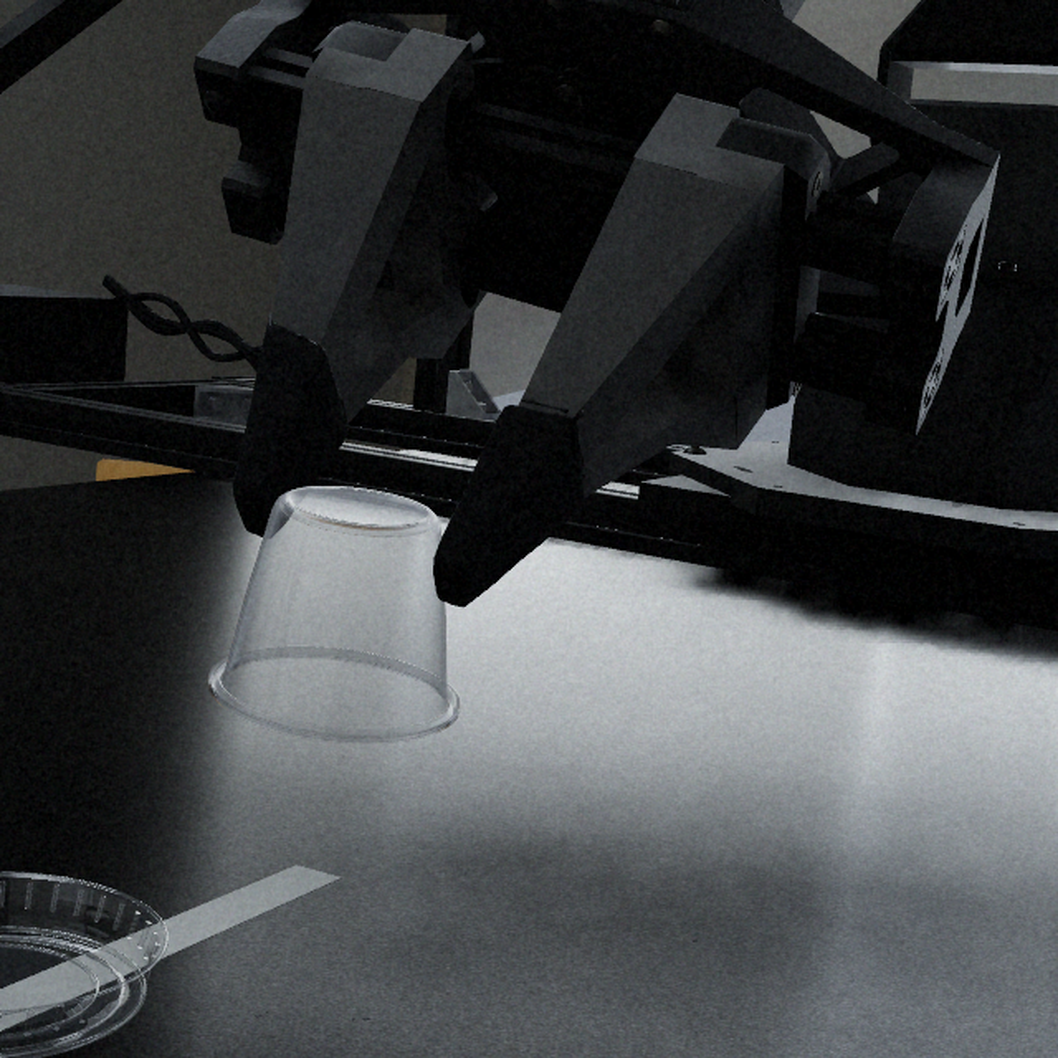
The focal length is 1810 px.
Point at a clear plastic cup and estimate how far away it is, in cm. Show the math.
Position in the image: (329, 657)
Opposite edges: (240, 614), (445, 614)
Span in pixels = 445 - 240 = 205 px
True span ≈ 3.4 cm
Distance from the camera = focal length · true span / span in pixels = 1810 · 3.4 / 205 = 30.0 cm
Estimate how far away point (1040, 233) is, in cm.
61.1
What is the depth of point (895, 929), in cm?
31.1
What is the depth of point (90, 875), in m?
0.302
